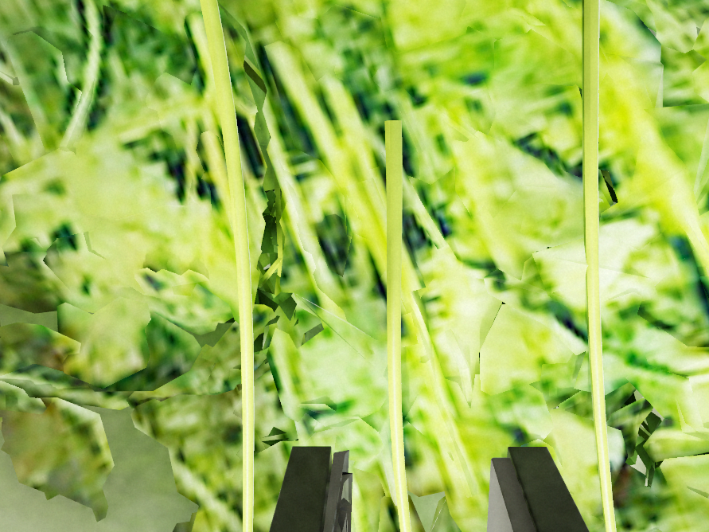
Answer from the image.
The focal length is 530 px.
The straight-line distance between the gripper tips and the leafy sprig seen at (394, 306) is 4.8 cm.
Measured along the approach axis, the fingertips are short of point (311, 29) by 6.3 cm.
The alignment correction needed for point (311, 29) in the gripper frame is 2.3 cm left and 8.5 cm up.
